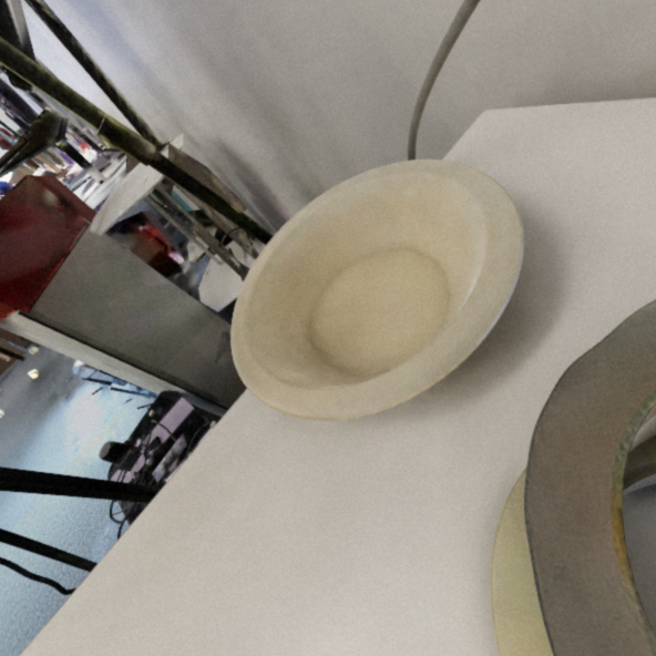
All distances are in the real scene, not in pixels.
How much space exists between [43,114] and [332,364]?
93.1 centimetres

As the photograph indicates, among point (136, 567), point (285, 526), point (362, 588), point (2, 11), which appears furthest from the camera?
point (2, 11)

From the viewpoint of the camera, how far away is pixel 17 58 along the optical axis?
37.4cm

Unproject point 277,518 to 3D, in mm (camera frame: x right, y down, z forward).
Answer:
(-25, 94, 157)

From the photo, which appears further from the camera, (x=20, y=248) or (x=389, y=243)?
(x=20, y=248)

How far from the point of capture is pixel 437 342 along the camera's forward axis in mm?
121

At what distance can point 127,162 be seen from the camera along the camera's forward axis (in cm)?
113.6

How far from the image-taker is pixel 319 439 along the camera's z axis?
16.9 cm

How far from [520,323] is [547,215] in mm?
66

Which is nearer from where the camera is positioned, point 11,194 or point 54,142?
point 11,194

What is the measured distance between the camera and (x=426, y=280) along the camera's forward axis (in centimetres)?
18.7

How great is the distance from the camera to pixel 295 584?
137 millimetres

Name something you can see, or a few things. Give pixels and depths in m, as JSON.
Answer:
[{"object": "grey duct tape roll", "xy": [588, 553], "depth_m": 0.050}, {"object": "cream bowl", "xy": [438, 237], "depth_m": 0.187}]

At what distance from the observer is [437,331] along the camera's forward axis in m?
0.166

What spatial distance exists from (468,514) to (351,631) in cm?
6.2

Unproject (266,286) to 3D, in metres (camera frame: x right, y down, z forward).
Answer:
(-0.040, -0.027, 0.212)

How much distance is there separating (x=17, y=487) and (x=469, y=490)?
22.67 inches

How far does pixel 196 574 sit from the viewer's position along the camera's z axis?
0.536 feet
